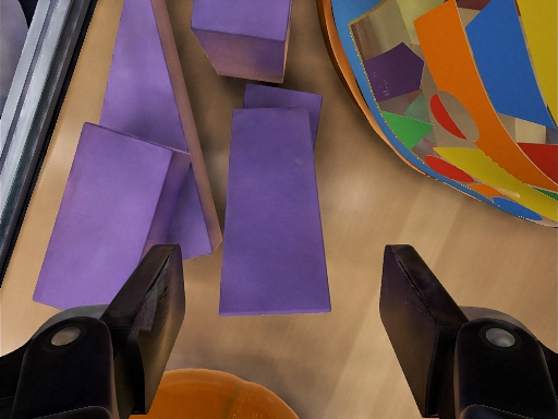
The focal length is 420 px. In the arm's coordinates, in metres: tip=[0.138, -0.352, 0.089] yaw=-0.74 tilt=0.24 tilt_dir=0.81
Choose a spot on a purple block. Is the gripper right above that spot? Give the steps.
Purple block: pixel (291, 282)
Spot straight below the gripper: (281, 247)
Offset right in the picture ≈ 0.003 m
Offset up in the picture ≈ -0.011 m
Picture right, in the arm's axes = (cos(yaw), sin(yaw)) = (cos(-0.74), sin(-0.74)) = (0.738, -0.674)
Picture up, in the arm's axes = (-sin(yaw), cos(yaw)) = (0.674, 0.738)
Move = offset right × picture right + offset up × picture up = 0.003 × (0.738, -0.674) + (-0.011) × (0.674, 0.738) = (-0.005, -0.010) m
Target = tip + move = (0.138, -0.352) + (-0.005, -0.010) = (0.133, -0.362) m
Length of the move = √((-0.005)² + (-0.010)²) = 0.011 m
Lined up (within 0.02 m)? 0.011 < 0.02, so yes
